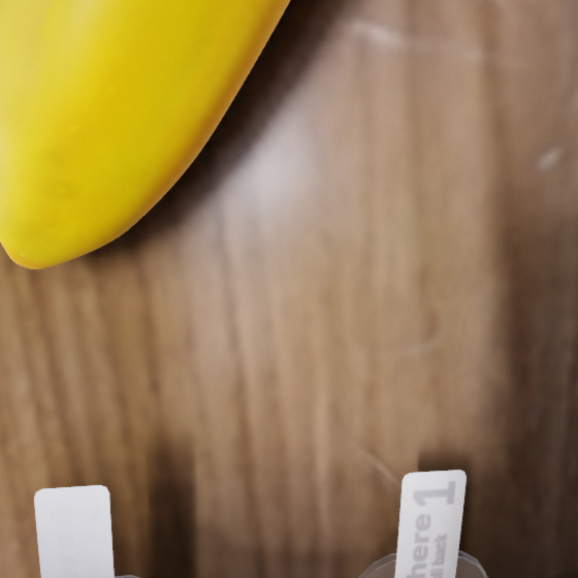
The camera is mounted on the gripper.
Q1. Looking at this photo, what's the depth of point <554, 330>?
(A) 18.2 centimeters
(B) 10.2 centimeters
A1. (B) 10.2 centimeters

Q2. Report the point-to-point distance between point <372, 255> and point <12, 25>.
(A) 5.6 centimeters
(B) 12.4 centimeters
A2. (A) 5.6 centimeters

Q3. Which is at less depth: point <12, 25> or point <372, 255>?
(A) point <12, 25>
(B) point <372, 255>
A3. (A) point <12, 25>

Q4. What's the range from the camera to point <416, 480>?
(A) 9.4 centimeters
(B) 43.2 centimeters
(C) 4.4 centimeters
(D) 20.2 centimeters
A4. (A) 9.4 centimeters

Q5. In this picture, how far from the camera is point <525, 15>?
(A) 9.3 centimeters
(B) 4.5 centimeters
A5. (A) 9.3 centimeters

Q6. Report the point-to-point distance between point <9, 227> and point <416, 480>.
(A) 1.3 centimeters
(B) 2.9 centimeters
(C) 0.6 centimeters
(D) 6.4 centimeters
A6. (D) 6.4 centimeters

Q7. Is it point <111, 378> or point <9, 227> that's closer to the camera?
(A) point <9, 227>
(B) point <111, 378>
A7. (A) point <9, 227>

